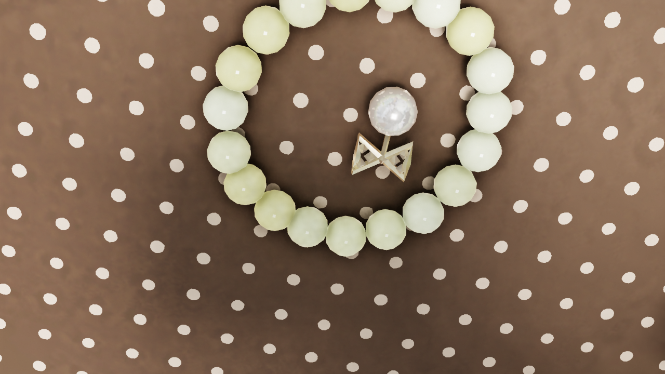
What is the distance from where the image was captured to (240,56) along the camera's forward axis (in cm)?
13.4

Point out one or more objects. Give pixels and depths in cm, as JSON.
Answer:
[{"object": "light green bead bracelet", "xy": [448, 186], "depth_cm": 14.6}, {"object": "pearl drop earring", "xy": [387, 110], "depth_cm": 13.6}]

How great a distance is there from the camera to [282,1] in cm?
12.9

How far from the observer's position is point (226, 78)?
13.5 cm

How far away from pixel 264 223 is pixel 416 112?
4.5 cm

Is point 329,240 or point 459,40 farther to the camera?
point 329,240

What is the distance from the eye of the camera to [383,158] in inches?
5.81

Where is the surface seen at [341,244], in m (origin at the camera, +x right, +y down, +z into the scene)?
(0.002, 0.014, 0.151)

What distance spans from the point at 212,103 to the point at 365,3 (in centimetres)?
4.0

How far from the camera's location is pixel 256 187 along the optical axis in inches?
5.76

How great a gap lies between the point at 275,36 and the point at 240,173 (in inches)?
1.32

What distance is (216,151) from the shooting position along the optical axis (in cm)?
14.2

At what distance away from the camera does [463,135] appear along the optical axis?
146 millimetres

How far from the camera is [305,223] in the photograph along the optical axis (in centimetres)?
15.0

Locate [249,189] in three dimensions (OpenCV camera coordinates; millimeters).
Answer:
(-19, 1, 145)
